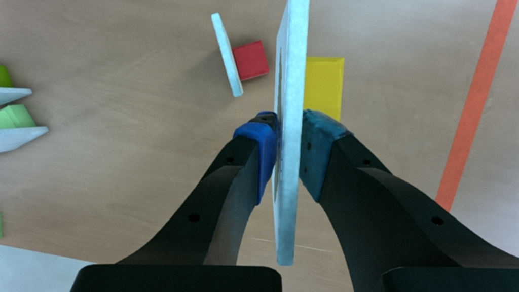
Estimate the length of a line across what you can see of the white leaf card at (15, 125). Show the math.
Actual size ≈ 4.3 cm
Opposite edges: (6, 107), (25, 143)
Size in pixels = √((25 - 6)² + (143 - 107)²) = 41 px
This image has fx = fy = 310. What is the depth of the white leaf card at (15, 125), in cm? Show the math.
Distance = focal length · actual size / size in pixels = 310 · 4.3 / 41 = 32.5 cm
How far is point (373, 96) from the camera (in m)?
0.330
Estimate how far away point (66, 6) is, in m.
0.321
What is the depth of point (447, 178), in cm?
34.4
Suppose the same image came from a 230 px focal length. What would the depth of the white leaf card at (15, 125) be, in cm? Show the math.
Distance = focal length · actual size / size in pixels = 230 · 4.3 / 41 = 24.1 cm
